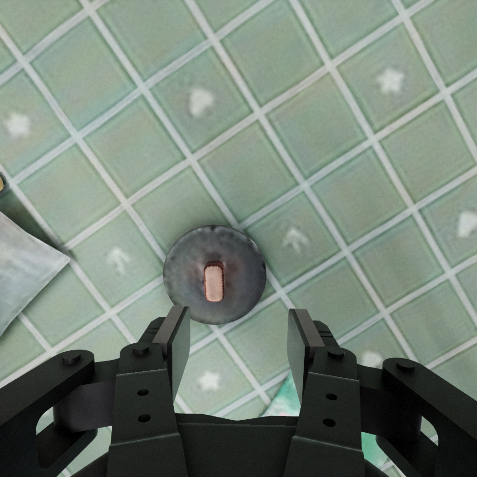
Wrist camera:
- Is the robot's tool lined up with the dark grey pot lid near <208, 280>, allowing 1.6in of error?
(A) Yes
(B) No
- (A) Yes
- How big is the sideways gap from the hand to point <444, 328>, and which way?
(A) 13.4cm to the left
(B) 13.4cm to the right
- (B) 13.4cm to the right
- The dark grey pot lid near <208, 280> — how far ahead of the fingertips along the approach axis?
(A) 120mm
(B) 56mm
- (B) 56mm
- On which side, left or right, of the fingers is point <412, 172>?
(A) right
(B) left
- (A) right
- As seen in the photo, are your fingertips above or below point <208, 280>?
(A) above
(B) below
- (B) below
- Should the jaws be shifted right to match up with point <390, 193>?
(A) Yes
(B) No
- (A) Yes
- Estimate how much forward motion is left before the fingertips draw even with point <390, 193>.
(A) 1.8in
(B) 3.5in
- (B) 3.5in
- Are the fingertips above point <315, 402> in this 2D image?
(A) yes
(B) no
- (A) yes
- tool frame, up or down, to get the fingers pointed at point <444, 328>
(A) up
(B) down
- (B) down
